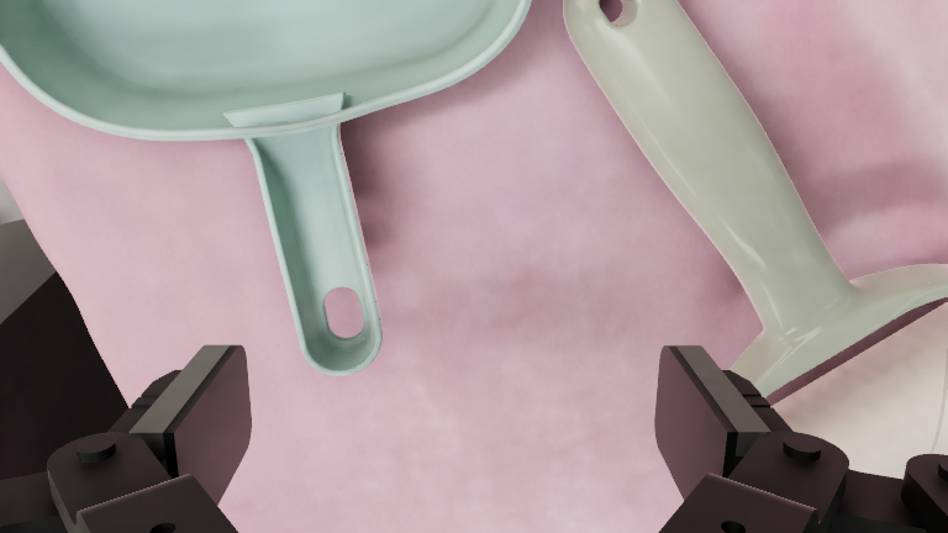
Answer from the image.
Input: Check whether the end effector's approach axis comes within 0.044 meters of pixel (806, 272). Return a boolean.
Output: false
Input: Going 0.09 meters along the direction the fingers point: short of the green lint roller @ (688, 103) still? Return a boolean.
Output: false
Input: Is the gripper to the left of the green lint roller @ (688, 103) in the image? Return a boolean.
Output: true
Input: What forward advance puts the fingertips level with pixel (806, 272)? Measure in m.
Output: The forward distance from the fingertips along the tool axis to pixel (806, 272) is 0.06 meters.
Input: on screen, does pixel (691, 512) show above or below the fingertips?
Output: Pixel (691, 512) appears below the fingertips in the shot.
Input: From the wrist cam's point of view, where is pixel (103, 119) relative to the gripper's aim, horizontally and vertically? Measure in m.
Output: The alignment correction needed for pixel (103, 119) in the gripper's frame is 0.09 meters to the left and 0.05 meters up.
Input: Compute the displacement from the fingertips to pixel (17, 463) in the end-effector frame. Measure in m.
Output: To land the fingertips on pixel (17, 463), translate the gripper 0.22 meters to the left, 0.13 meters down and 0.19 meters forward.
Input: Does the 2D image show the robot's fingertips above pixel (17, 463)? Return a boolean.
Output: True.
